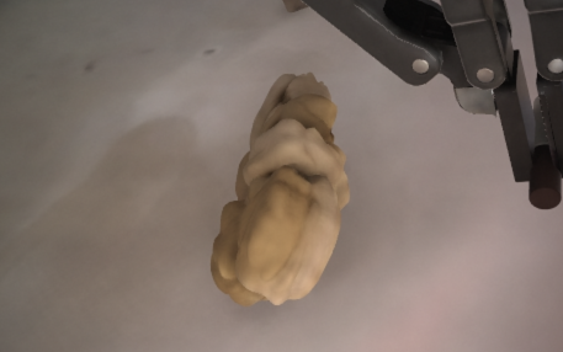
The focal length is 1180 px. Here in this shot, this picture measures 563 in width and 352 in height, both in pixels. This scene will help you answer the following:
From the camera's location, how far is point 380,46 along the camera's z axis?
0.348m

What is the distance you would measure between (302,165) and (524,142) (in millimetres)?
108

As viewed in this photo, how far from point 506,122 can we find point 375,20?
2.08 inches

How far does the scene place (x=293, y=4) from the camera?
2.200 feet

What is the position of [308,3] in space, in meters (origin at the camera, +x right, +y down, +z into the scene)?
(0.008, -0.050, 0.344)

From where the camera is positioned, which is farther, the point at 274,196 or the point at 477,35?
the point at 274,196

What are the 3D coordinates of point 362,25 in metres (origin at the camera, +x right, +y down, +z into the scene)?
(0.024, -0.044, 0.345)

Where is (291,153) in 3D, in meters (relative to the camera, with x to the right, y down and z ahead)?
(0.004, -0.009, 0.446)

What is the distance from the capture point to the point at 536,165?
1.202 ft

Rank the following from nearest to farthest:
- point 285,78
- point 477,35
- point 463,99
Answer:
point 477,35, point 463,99, point 285,78

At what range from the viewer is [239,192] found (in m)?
0.488

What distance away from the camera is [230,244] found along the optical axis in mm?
450

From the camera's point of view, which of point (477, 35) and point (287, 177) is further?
point (287, 177)

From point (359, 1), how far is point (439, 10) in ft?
0.109

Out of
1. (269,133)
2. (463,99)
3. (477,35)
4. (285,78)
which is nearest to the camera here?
(477,35)

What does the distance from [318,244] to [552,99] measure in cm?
11.1

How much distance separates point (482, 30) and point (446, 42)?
15mm

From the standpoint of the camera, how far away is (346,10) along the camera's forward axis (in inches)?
13.50

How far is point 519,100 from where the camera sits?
0.354 metres

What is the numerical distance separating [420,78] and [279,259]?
3.89 inches

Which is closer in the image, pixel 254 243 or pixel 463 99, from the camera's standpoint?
pixel 463 99

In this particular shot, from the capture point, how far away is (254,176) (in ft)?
1.507

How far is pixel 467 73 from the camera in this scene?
348mm
